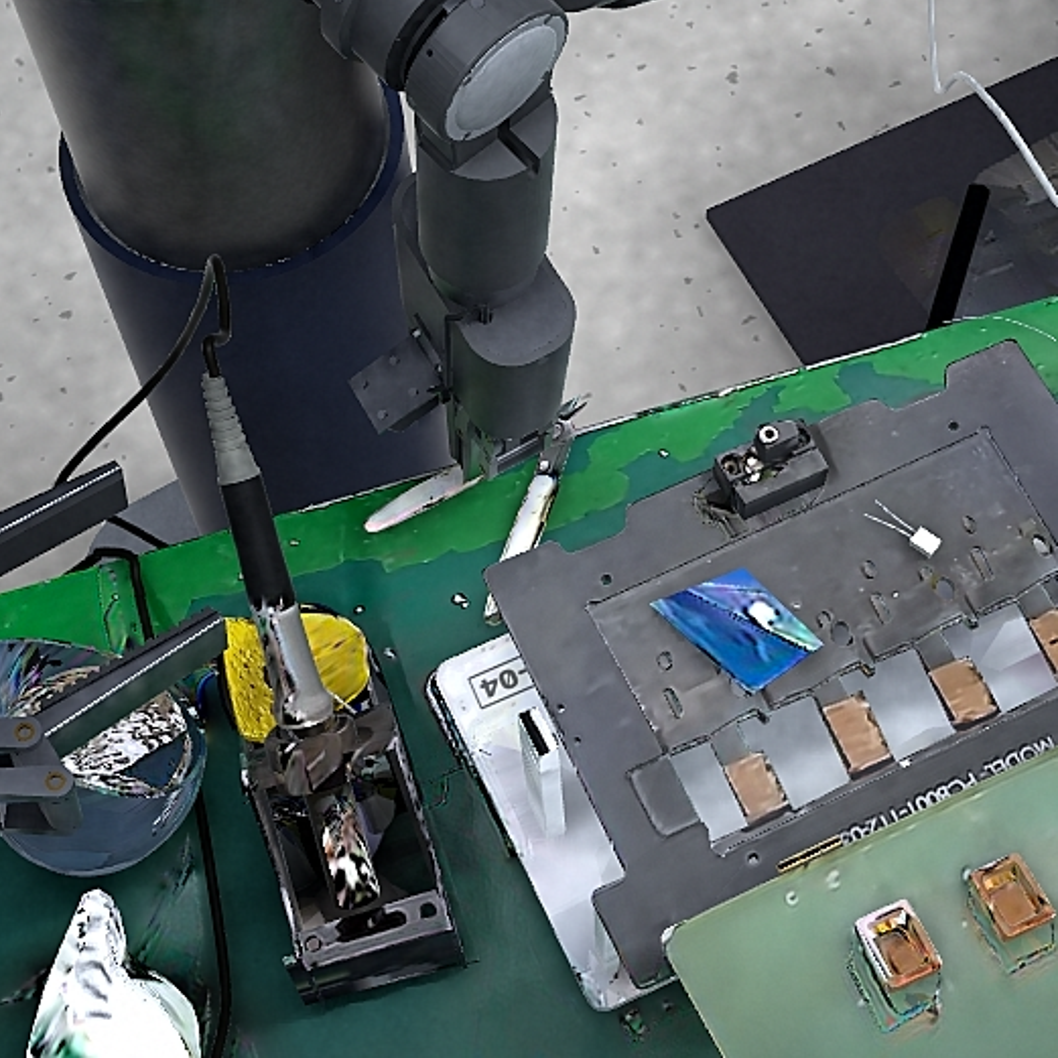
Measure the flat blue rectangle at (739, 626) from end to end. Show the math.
True size ≈ 4.9 cm
Endpoints: (696, 586), (786, 671)
Size in pixels = √((786 − 696)² + (671 − 586)²) = 124 px
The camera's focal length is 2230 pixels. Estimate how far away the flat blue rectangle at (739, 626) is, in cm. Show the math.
Depth = focal length × true size / size in pixels = 2230 × 4.9 / 124 = 88.1 cm
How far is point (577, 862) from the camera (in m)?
0.951
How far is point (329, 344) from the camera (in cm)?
117.3
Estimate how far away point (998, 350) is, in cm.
93.1
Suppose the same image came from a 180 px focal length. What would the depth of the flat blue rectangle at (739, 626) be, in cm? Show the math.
Depth = focal length × true size / size in pixels = 180 × 4.9 / 124 = 7.1 cm
